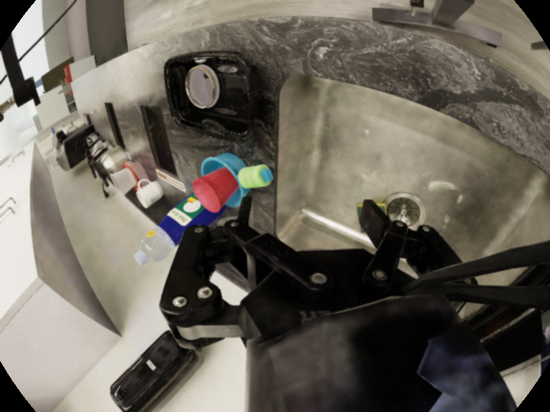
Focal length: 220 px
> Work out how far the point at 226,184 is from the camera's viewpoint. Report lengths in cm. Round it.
41 centimeters
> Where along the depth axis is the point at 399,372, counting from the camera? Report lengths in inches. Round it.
1 inch
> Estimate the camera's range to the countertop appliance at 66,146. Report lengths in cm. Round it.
89 centimeters
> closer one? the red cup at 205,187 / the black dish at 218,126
The black dish
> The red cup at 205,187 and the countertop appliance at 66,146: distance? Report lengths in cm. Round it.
129 centimeters
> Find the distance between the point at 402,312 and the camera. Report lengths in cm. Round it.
4 centimeters
